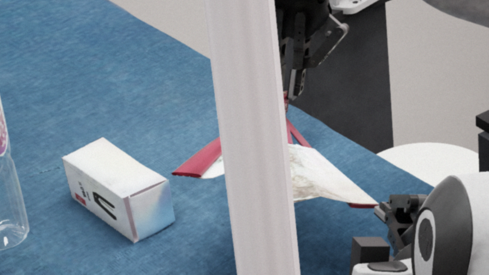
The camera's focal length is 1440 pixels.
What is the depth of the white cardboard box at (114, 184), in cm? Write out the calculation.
True size ≈ 14.5 cm
Edge pixels: (71, 152), (169, 224)
Size in pixels = sqrt((169 - 71)^2 + (224 - 152)^2) = 122 px
Distance from the camera = focal length * true size / size in pixels = 1440 * 14.5 / 122 = 171.1 cm
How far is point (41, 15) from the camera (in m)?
2.10
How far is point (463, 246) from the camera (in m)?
1.05
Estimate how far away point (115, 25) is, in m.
2.04
